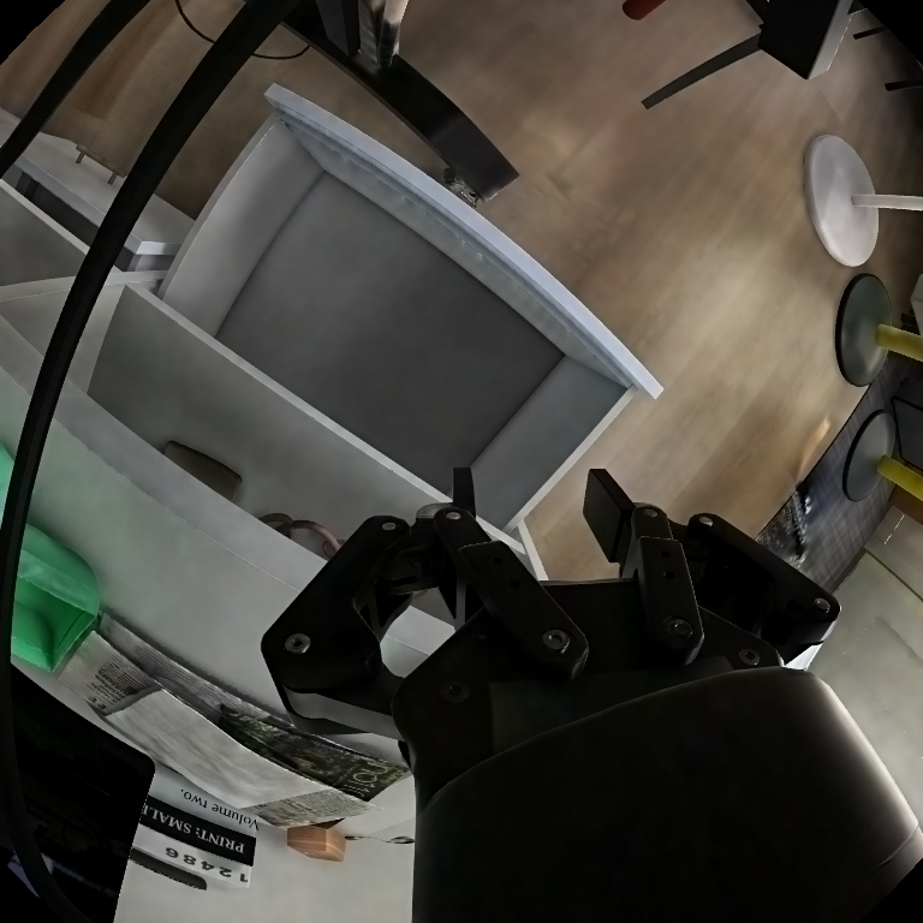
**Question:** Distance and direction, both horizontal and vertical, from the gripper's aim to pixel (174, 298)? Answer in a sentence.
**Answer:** In the wrist camera view, aligning the jaws with pixel (174, 298) takes a move of 34.4cm to the left and 10.6cm up.

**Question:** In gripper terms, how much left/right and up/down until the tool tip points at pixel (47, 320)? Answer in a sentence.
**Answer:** Before approaching pixel (47, 320), the arm must first move 35.6cm to the left and 10.2cm up.

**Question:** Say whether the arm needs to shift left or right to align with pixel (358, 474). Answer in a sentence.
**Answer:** With the gripper as reference, pixel (358, 474) sits to the left.

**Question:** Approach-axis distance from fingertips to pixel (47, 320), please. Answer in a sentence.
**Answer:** The along-axis distance from the fingertips to pixel (47, 320) works out to 8.2cm.

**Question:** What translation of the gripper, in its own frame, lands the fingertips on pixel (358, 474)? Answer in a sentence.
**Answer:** Using the gripper's own axes, the move from the fingertips to pixel (358, 474) is 12.3cm to the left, 8.5cm down and 21.0cm forward.

